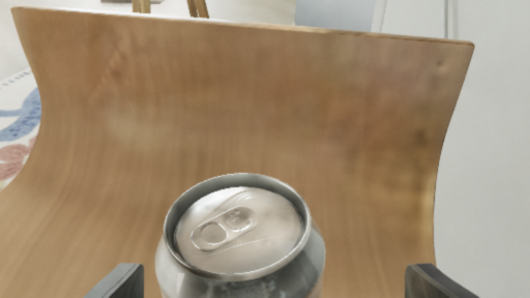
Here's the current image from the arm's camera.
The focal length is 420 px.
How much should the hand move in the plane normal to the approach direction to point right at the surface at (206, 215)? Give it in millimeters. Left 26mm and up 20mm.
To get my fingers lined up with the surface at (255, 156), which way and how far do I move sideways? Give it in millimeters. Left 12mm.
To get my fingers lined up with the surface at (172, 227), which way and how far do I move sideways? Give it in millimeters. Left 39mm.
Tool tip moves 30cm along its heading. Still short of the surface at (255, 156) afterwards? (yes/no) No.
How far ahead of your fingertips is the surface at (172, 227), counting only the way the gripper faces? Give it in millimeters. About 9mm.
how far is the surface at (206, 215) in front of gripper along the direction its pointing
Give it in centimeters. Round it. About 1cm.
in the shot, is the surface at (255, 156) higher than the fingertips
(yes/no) Yes.
